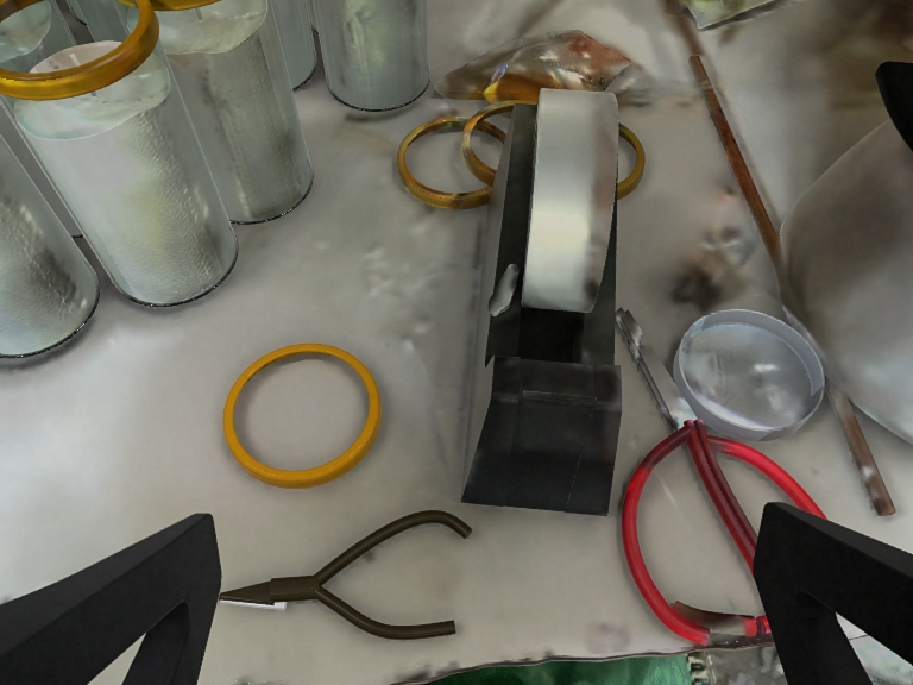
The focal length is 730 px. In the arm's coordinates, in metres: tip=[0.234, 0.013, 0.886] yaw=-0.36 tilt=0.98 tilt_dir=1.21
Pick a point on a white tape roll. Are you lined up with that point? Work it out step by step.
White tape roll: pixel (555, 232)
Where the gripper would land if lowered straight down: below the image
Offset right in the image ~ 0.032 m
Offset up in the image ~ 0.147 m
Image right, in the arm's axes = (cos(yaw), sin(yaw)) = (cos(-0.36), sin(-0.36)) = (0.936, -0.352)
Image up, in the arm's axes = (-sin(yaw), cos(yaw)) = (0.352, 0.936)
Move = offset right * image right + offset up * image up = 0.032 * (0.936, -0.352) + 0.147 * (0.352, 0.936) = (0.082, 0.126) m
New position = tip + move = (0.234, 0.013) + (0.082, 0.126) = (0.316, 0.139) m
Length of the move = sqrt(0.082**2 + 0.126**2) = 0.150 m
Lined up (within 0.02 m)? 0.150 >= 0.02, so no
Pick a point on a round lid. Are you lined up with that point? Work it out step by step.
Round lid: pixel (768, 366)
Where the gripper would land if lowered straight down: below the image
Offset right in the image ~ 0.153 m
Offset up in the image ~ 0.155 m
Image right, in the arm's axes = (cos(yaw), sin(yaw)) = (cos(-0.36), sin(-0.36)) = (0.936, -0.352)
Image up, in the arm's axes = (-sin(yaw), cos(yaw)) = (0.352, 0.936)
Move = offset right * image right + offset up * image up = 0.153 * (0.936, -0.352) + 0.155 * (0.352, 0.936) = (0.198, 0.091) m
New position = tip + move = (0.234, 0.013) + (0.198, 0.091) = (0.432, 0.104) m
Length of the move = sqrt(0.198**2 + 0.091**2) = 0.218 m
Lined up (within 0.02 m)? 0.218 >= 0.02, so no
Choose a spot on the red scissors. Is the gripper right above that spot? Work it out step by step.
Red scissors: pixel (668, 391)
Where the gripper would land if lowered straight down: below the image
Offset right in the image ~ 0.099 m
Offset up in the image ~ 0.139 m
Image right, in the arm's axes = (cos(yaw), sin(yaw)) = (cos(-0.36), sin(-0.36)) = (0.936, -0.352)
Image up, in the arm's axes = (-sin(yaw), cos(yaw)) = (0.352, 0.936)
Move = offset right * image right + offset up * image up = 0.099 * (0.936, -0.352) + 0.139 * (0.352, 0.936) = (0.142, 0.095) m
New position = tip + move = (0.234, 0.013) + (0.142, 0.095) = (0.376, 0.108) m
Length of the move = sqrt(0.142**2 + 0.095**2) = 0.171 m
Lined up (within 0.02 m)? 0.171 >= 0.02, so no
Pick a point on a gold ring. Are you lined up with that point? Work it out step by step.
Gold ring: pixel (253, 465)
Where the gripper would land if lowered straight down: below the image
Offset right in the image ~ -0.097 m
Offset up in the image ~ 0.098 m
Image right, in the arm's axes = (cos(yaw), sin(yaw)) = (cos(-0.36), sin(-0.36)) = (0.936, -0.352)
Image up, in the arm's axes = (-sin(yaw), cos(yaw)) = (0.352, 0.936)
Move = offset right * image right + offset up * image up = -0.097 * (0.936, -0.352) + 0.098 * (0.352, 0.936) = (-0.056, 0.126) m
New position = tip + move = (0.234, 0.013) + (-0.056, 0.126) = (0.178, 0.139) m
Length of the move = sqrt((-0.056)**2 + 0.126**2) = 0.138 m
Lined up (within 0.02 m)? 0.138 >= 0.02, so no
